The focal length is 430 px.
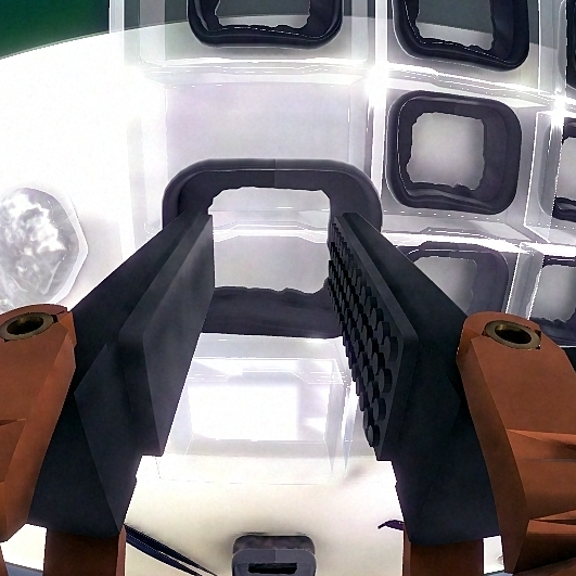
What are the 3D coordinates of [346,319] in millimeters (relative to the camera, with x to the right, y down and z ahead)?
(11, 6, 81)

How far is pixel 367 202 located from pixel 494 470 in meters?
0.09

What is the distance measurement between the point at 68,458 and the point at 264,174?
0.08 meters

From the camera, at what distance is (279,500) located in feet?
0.76

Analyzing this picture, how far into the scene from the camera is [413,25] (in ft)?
0.45

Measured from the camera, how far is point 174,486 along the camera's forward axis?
227 millimetres

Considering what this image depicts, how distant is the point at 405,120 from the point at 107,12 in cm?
12.4

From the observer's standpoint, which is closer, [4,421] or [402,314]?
[4,421]

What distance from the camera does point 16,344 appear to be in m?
0.03

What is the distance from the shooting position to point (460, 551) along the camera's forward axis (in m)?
0.04

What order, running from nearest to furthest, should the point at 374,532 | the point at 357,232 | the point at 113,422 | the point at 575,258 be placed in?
the point at 113,422 < the point at 357,232 < the point at 575,258 < the point at 374,532

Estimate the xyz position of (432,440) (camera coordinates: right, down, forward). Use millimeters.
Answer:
(16, 16, 42)

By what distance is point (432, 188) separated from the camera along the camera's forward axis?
16.0 centimetres

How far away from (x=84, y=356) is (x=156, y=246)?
0.04 m

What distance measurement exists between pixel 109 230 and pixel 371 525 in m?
0.23

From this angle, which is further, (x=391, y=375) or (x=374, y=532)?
(x=374, y=532)

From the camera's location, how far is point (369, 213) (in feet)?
0.35

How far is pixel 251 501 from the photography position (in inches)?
9.15

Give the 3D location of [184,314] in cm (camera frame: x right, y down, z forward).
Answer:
(-1.8, 0.4, 7.2)

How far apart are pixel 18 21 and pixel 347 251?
0.562 ft

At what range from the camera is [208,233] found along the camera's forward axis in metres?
0.10

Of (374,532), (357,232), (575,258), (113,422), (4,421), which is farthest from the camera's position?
(374,532)

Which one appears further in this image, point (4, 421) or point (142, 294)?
point (142, 294)
